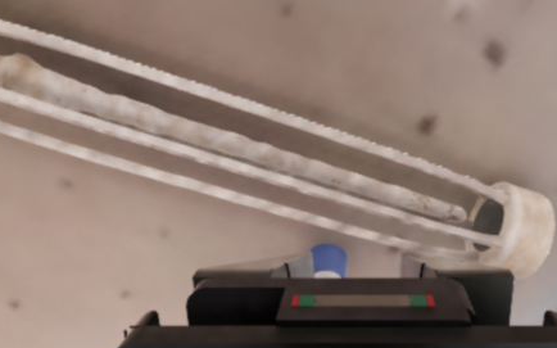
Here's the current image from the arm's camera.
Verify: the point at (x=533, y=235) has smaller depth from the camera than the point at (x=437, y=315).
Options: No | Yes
No

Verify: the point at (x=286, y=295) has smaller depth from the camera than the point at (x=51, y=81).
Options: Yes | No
Yes

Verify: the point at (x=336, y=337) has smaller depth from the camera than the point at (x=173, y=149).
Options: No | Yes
Yes

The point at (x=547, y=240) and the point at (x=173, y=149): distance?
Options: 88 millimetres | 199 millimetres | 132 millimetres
132 millimetres

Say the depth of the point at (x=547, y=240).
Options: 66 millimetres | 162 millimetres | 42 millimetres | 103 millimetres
162 millimetres

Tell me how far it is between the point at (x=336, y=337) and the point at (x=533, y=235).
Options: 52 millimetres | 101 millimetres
101 millimetres

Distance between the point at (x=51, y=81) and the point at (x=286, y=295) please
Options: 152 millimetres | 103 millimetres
103 millimetres

